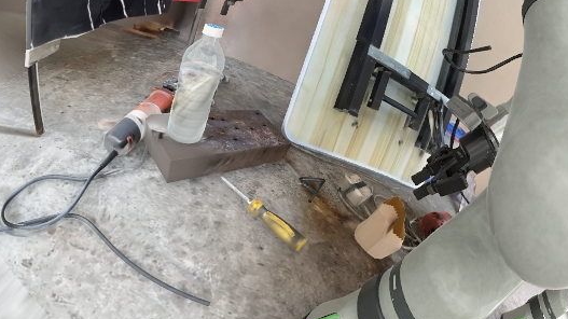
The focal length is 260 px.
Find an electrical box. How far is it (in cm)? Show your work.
Location: (358, 185)
Edge pixels: (342, 177), (366, 201)
Span in the image = sqrt((366 - 342)^2 + (201 - 177)^2) = 34 px
True span ≈ 8.7 cm
Depth = focal length * true span / span in the image = 260 * 8.7 / 34 = 66.5 cm
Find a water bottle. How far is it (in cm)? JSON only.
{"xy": [185, 105], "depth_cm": 41.2}
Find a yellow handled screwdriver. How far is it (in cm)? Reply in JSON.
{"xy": [280, 224], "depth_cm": 45.5}
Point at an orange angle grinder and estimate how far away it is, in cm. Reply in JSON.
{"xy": [156, 102], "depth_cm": 52.6}
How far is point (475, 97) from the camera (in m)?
0.325
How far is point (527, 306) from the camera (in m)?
0.437
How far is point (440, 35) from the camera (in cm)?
61.1
